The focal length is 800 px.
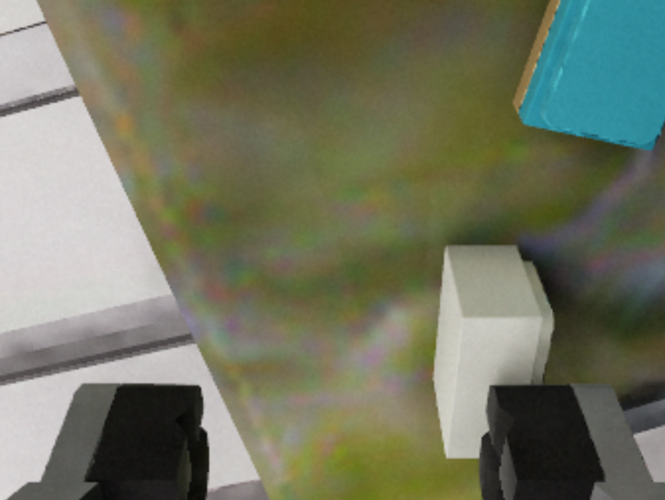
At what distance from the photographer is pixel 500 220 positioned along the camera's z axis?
0.346ft

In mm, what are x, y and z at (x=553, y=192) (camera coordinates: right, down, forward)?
(28, -7, 103)

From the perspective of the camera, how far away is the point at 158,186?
4.04 inches

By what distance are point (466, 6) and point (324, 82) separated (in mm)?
18

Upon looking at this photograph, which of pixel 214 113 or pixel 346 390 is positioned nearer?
pixel 214 113

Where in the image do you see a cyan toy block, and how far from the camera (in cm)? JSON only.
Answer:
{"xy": [642, 62], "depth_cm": 8.5}

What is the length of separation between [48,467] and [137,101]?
1.69 inches

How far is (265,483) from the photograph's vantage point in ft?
0.44

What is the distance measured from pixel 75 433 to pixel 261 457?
1.79 inches

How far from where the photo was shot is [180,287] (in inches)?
4.38

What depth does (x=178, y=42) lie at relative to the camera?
92mm

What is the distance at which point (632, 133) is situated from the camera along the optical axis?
9.0 centimetres

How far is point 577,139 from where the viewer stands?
0.10 m

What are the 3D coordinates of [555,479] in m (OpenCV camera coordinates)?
(0.024, 0.024, 0.085)

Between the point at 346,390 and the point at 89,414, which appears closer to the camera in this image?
the point at 89,414

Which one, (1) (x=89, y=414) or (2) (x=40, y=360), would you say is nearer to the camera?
(1) (x=89, y=414)

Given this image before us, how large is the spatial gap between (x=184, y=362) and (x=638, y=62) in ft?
0.24

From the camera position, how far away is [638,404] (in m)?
0.12

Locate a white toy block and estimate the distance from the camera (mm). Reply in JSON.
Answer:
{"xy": [506, 317], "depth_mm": 94}
